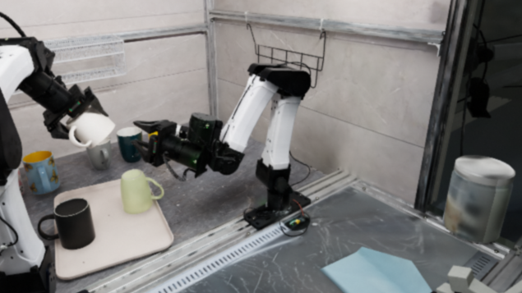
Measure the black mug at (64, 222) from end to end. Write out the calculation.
Actual span ≈ 11.5 cm
Edge pixels: (60, 202), (70, 249)
Span in the image = √((70 - 60)² + (249 - 202)²) = 48 px
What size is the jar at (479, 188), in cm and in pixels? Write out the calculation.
Actual span ≈ 20.8 cm
Edge pixels: (467, 240), (488, 156)
Span in the image = √((488 - 467)² + (240 - 156)²) = 87 px
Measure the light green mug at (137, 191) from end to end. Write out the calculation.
Actual span ≈ 11.9 cm
Edge pixels: (120, 191), (163, 191)
Span in the image = 163 - 120 = 43 px
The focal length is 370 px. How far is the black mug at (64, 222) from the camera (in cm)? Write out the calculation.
Distance = focal length × actual span / span in the image = 370 × 11.5 / 48 = 88.6 cm
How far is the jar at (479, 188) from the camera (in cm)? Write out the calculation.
Distance = focal length × actual span / span in the image = 370 × 20.8 / 87 = 88.5 cm
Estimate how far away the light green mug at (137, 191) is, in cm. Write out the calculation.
Distance = focal length × actual span / span in the image = 370 × 11.9 / 43 = 102.4 cm
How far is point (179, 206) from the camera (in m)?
1.065
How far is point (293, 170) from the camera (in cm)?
124.3
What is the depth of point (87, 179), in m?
1.222
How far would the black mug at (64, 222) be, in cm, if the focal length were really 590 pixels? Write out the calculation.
Distance = focal length × actual span / span in the image = 590 × 11.5 / 48 = 141.4 cm
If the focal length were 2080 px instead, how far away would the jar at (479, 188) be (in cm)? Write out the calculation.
Distance = focal length × actual span / span in the image = 2080 × 20.8 / 87 = 497.3 cm
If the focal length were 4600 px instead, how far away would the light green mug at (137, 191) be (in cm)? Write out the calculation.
Distance = focal length × actual span / span in the image = 4600 × 11.9 / 43 = 1273.0 cm
